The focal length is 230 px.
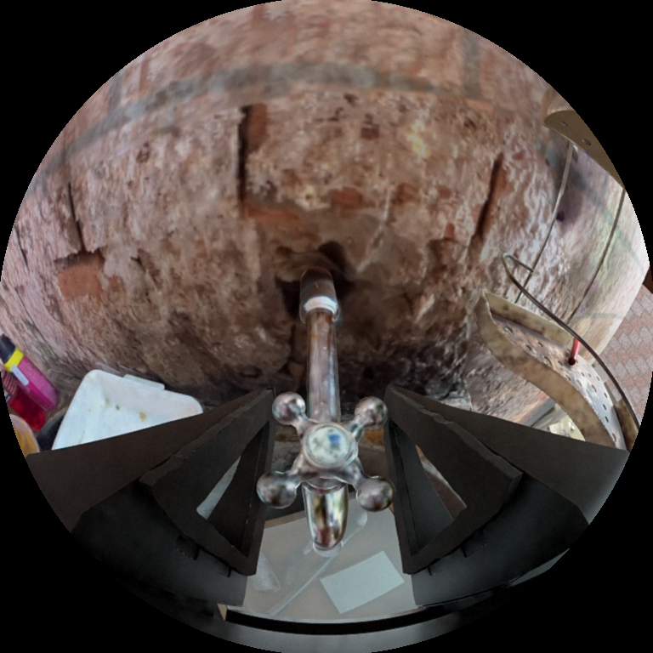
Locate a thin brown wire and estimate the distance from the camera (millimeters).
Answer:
[538, 305], 116 millimeters

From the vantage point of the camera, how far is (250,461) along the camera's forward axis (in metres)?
0.062

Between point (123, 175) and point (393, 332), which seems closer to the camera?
point (123, 175)

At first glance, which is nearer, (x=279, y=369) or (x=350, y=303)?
(x=350, y=303)

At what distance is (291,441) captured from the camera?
0.986 ft

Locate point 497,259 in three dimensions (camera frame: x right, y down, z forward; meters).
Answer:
(0.180, -0.070, 0.184)

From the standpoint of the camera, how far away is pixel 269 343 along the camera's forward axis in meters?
0.243

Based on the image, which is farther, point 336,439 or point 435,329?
point 435,329

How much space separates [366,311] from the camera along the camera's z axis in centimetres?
22.3

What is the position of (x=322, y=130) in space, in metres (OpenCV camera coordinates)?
(-0.003, -0.133, 0.114)

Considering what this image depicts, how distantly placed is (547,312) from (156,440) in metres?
0.212

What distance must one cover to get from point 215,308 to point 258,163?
0.460 feet

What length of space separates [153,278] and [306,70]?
0.731ft

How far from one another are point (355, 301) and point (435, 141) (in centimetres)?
16.0

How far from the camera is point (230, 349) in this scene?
245mm

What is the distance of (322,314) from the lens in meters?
0.169

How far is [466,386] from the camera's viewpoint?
340mm

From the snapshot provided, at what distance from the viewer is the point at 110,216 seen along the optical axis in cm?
12.4

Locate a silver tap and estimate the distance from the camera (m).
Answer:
(332, 459), 0.057 m
